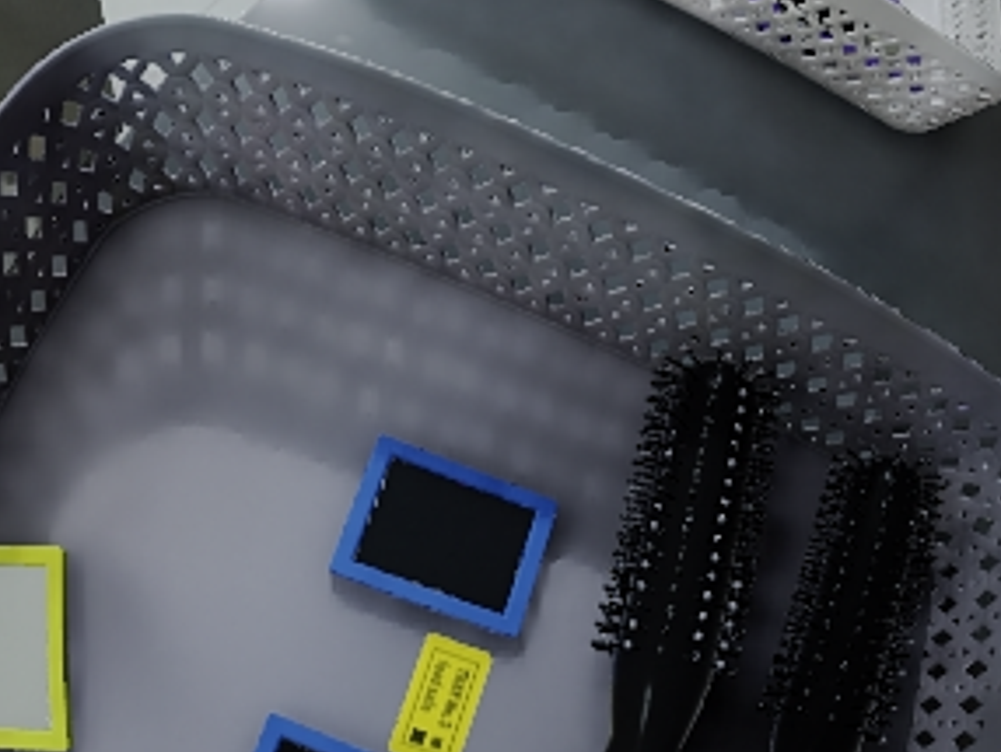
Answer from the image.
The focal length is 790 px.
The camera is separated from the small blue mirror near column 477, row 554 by 8.4 inches.
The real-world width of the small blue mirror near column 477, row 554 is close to 2.1 inches.
